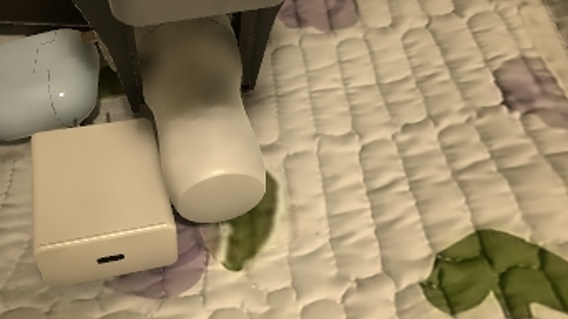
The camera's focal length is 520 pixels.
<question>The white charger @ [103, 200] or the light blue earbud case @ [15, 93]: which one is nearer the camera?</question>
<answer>The white charger.</answer>
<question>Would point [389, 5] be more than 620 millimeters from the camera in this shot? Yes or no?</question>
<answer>No.</answer>
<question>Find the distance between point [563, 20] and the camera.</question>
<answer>243 millimeters.</answer>
